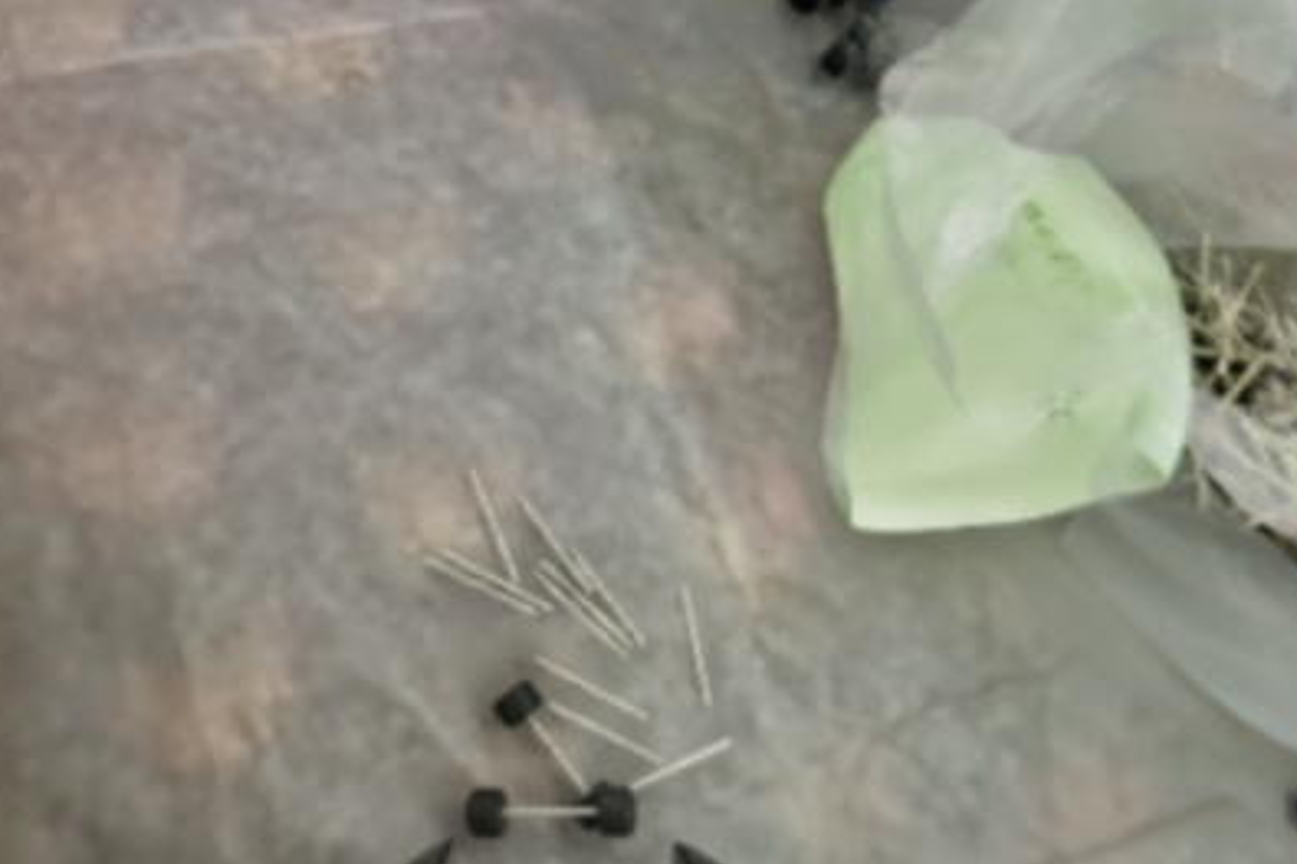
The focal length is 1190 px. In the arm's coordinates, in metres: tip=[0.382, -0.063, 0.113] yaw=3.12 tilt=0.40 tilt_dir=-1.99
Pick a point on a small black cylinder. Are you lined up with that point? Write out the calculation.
Small black cylinder: at (615, 813)
Where the gripper would land: (537, 853)
Offset right in the image ≈ 0.012 m
Offset up in the image ≈ 0.007 m
Image right, in the arm's axes = (cos(yaw), sin(yaw)) = (cos(3.12), sin(3.12)) = (-1.000, 0.022)
Image up, in the arm's axes = (-sin(yaw), cos(yaw)) = (-0.022, -1.000)
Move = offset right * image right + offset up * image up = 0.012 * (-1.000, 0.022) + 0.007 * (-0.022, -1.000) = (-0.012, -0.007) m
Target = tip + move = (0.382, -0.063) + (-0.012, -0.007) = (0.370, -0.070) m
Length of the move = sqrt((-0.012)^2 + (-0.007)^2) = 0.014 m
Lined up (within 0.02 m)? 0.014 < 0.02, so yes
